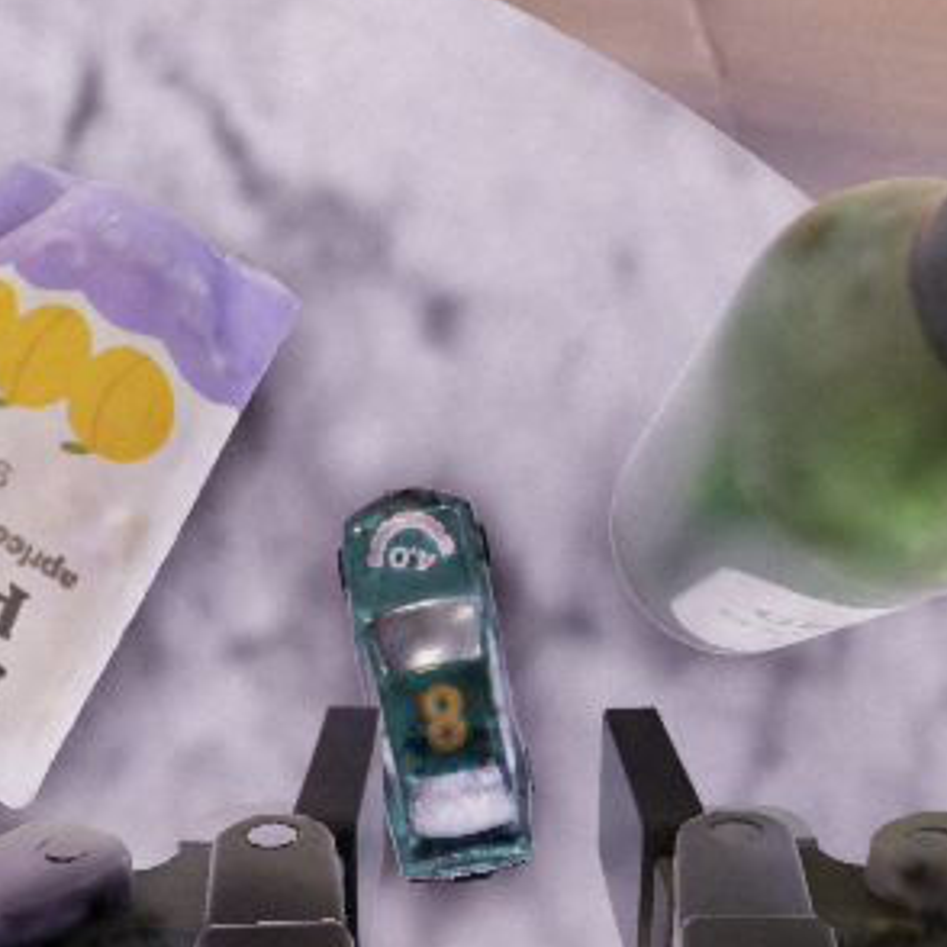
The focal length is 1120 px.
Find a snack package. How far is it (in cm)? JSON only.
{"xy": [66, 404], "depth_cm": 18.8}
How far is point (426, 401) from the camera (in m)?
0.217
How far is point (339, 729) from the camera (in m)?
0.134
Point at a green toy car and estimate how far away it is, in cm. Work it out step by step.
Pixel: (410, 581)
Endpoints: (400, 490), (474, 881)
Size in the image = sqrt((474 - 400)^2 + (881 - 490)^2) = 398 px
Real size: about 7.1 cm
Distance from the camera = focal length * real size / size in the image = 1120 * 7.1 / 398 = 20.0 cm
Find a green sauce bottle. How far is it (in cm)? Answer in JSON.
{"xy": [781, 446], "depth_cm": 11.2}
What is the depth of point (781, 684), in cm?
20.5
